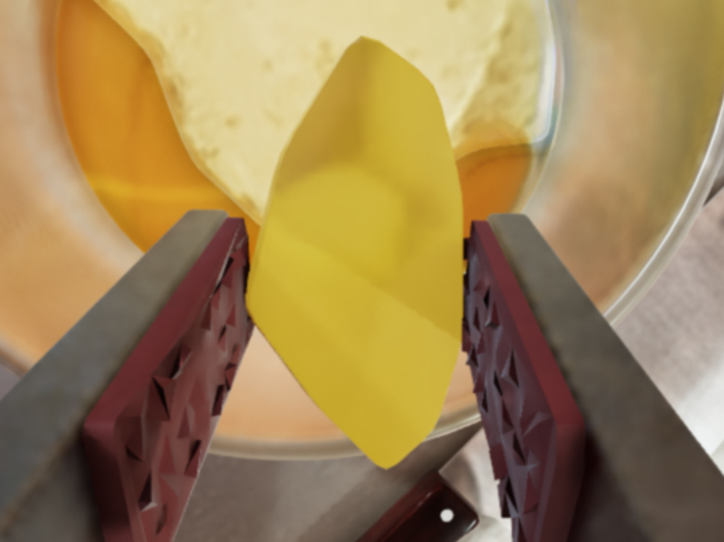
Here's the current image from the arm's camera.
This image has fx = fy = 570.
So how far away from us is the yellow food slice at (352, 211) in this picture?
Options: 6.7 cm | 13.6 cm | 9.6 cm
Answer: 6.7 cm
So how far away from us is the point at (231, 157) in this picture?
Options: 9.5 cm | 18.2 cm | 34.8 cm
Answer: 18.2 cm
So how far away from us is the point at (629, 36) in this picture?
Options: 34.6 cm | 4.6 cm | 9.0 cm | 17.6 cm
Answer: 17.6 cm
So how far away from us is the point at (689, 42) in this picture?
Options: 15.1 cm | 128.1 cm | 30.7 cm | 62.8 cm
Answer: 15.1 cm
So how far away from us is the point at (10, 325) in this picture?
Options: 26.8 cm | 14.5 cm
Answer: 14.5 cm
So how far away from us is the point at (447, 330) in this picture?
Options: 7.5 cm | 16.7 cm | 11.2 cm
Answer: 7.5 cm
